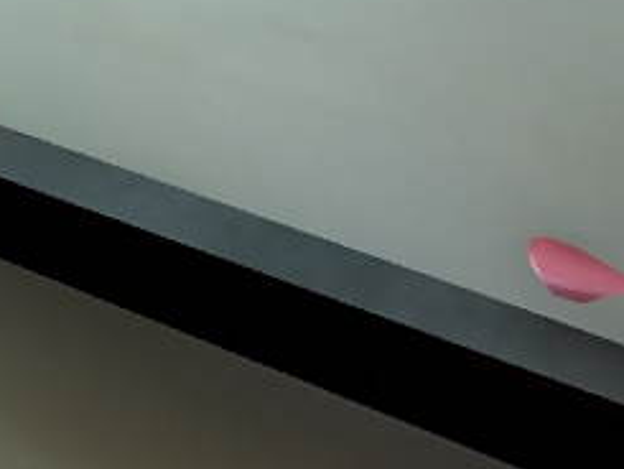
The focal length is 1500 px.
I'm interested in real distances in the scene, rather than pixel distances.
- Estimate the distance that separates the spot at (148, 72) and the spot at (538, 279).
- 7.5 centimetres
- What's the straight distance from the spot at (187, 197) over to the spot at (62, 370)?
- 12.2 centimetres
- Which one is more in the foreground, the spot at (431, 212) or the spot at (113, 238)?
- The spot at (431, 212)
